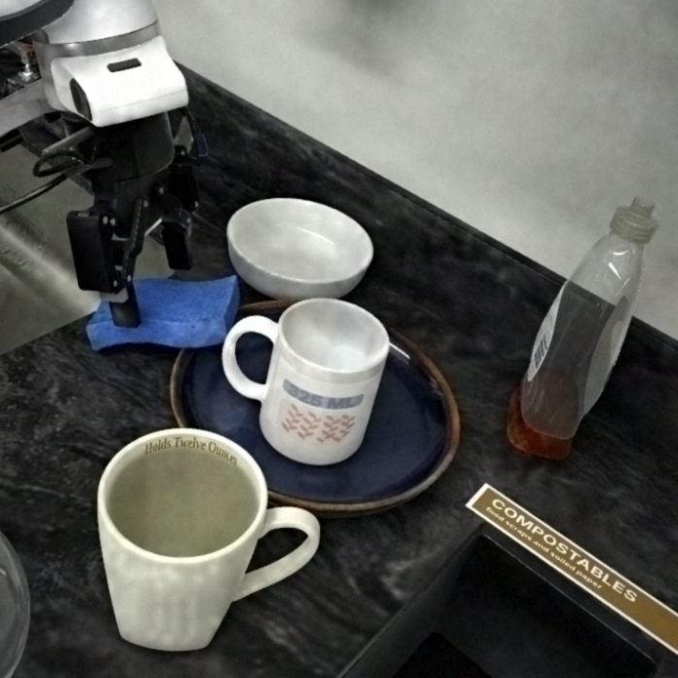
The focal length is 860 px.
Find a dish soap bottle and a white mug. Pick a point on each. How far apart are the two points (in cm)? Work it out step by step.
Dish soap bottle: pixel (578, 357), depth ≈ 62.4 cm
White mug: pixel (329, 389), depth ≈ 58.7 cm
Gap in the image plane ≈ 18.4 cm
Depth gap = 62.4 − 58.7 = 3.7 cm
Distance = √(gap in the image plane² + depth gap²) = √(18.4² + 3.7²) = 18.8 cm
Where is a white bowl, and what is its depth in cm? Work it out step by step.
Pixel: (273, 255)
Edge pixels: (228, 249), (373, 249)
Size in pixels = 373 − 228 = 145 px
Real size ≈ 13.8 cm
Distance = focal length × real size / size in pixels = 860 × 13.8 / 145 = 81.8 cm
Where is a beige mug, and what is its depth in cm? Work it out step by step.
Pixel: (183, 479)
Edge pixels: (110, 592), (260, 468)
Size in pixels = √((260 − 110)² + (592 − 468)²) = 195 px
Real size ≈ 10.6 cm
Distance = focal length × real size / size in pixels = 860 × 10.6 / 195 = 46.7 cm
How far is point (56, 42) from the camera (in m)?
0.56
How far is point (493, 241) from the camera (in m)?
0.76
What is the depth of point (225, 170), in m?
0.94
